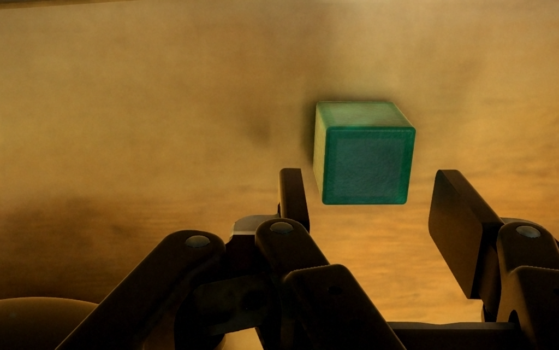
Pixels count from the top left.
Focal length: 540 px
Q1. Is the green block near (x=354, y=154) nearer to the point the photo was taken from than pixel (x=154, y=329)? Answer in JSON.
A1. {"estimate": false}

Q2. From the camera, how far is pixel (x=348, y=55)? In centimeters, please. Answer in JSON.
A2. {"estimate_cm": 18.9}

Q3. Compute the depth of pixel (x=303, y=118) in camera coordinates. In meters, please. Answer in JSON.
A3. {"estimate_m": 0.198}

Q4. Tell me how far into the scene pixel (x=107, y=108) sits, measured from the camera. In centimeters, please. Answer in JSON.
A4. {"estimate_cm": 19.3}

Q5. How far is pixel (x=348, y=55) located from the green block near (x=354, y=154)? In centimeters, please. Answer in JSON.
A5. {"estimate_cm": 3.9}

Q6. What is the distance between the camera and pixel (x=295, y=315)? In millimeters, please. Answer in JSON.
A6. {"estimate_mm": 96}

